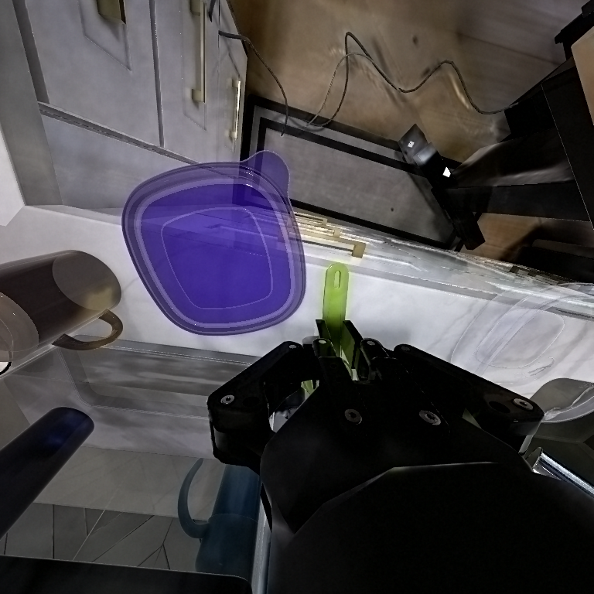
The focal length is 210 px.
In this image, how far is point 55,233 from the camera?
0.677 feet

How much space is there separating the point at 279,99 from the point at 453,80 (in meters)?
0.71

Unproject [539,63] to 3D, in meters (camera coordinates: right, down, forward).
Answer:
(0.954, -0.920, 0.809)

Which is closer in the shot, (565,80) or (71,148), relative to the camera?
(71,148)

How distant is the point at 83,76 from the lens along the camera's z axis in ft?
0.77

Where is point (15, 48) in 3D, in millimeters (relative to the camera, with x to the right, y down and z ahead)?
(-235, -208, 172)

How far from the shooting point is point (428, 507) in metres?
0.03

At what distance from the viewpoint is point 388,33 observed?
781 mm

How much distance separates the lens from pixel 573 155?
39.4cm

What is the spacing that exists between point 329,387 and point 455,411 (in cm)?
7.1

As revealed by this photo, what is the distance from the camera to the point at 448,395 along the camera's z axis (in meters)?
0.11

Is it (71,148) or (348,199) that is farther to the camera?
(348,199)

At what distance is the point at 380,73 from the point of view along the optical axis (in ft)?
2.72

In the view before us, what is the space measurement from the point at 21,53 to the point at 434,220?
1.29 m

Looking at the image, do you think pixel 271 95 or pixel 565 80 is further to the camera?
pixel 271 95

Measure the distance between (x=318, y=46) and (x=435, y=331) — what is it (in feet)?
3.79

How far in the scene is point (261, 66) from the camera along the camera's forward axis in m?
0.82
